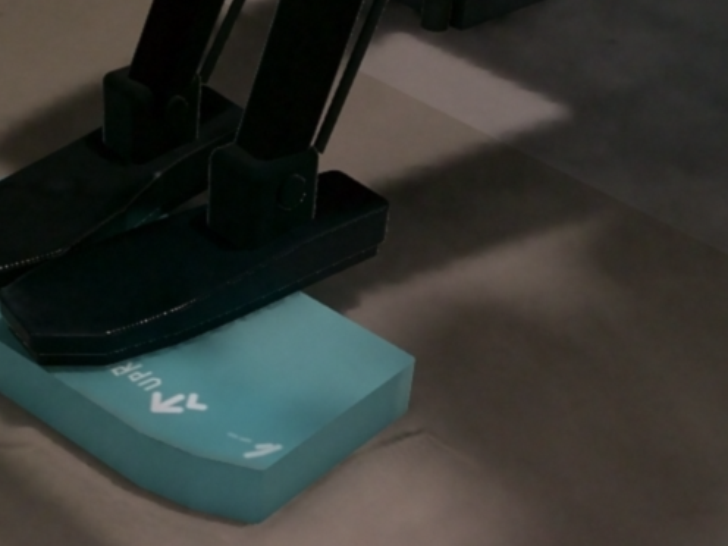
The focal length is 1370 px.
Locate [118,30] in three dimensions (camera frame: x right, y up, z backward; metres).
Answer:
(-0.226, 0.223, -1.261)

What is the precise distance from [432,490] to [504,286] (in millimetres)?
225

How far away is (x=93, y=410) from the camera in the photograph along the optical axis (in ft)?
2.511

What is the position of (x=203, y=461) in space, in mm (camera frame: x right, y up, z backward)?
(-86, -101, -735)

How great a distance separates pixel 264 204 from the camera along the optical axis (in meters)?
0.824

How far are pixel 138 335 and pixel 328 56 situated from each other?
19.9 cm

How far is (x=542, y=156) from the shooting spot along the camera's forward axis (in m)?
1.140

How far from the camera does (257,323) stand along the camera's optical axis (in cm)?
83.9

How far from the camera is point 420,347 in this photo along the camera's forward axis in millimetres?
903

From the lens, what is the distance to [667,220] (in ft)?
3.521

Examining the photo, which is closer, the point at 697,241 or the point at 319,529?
the point at 319,529

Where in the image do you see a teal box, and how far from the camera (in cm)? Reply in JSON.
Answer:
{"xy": [219, 401], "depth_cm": 77.4}

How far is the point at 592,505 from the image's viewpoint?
794mm

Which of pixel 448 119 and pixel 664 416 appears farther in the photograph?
pixel 448 119

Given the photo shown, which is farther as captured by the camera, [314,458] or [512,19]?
[512,19]

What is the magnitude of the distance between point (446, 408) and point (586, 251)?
22.8 centimetres

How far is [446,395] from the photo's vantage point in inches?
34.01

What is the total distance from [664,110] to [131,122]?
54.2 cm
